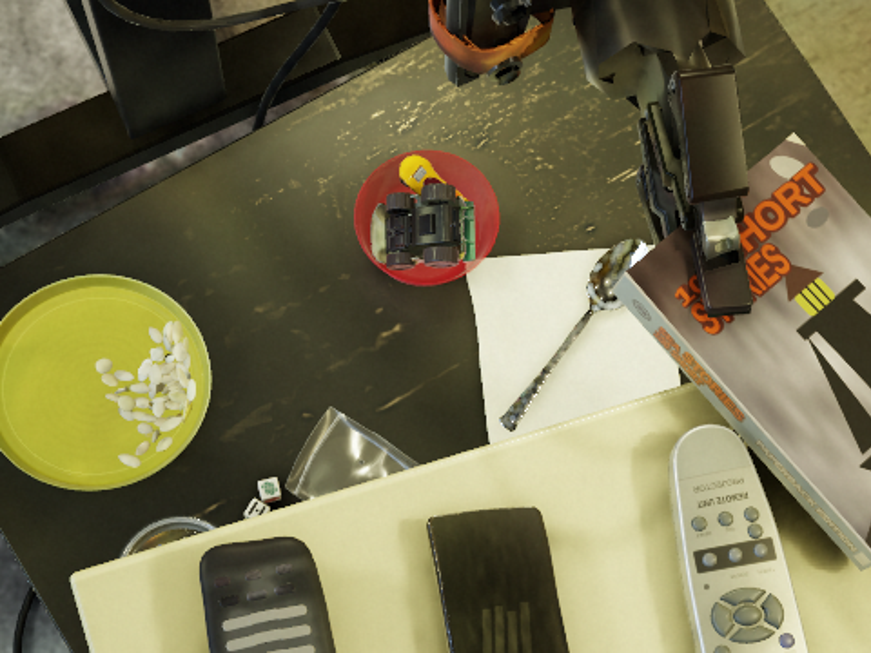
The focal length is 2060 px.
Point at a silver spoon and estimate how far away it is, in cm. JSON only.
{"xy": [608, 276], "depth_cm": 174.7}
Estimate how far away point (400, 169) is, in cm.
170.7
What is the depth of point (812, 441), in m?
0.912
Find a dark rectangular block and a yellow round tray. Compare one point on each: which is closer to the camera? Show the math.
Dark rectangular block: pixel (508, 550), depth: about 90.6 cm
Yellow round tray: pixel (49, 381), depth: about 167.4 cm
Comparison: 90.6 < 167.4
Closer to the camera: dark rectangular block
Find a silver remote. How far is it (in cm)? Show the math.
Location: (726, 559)
Edge pixels: (676, 555), (778, 533)
Size in the image = sqrt((778 - 676)^2 + (555 - 533)^2) = 104 px
Real size: about 4.6 cm
Depth = focal length * real size / size in the image = 2060 * 4.6 / 104 = 91.1 cm
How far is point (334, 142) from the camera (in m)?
1.764
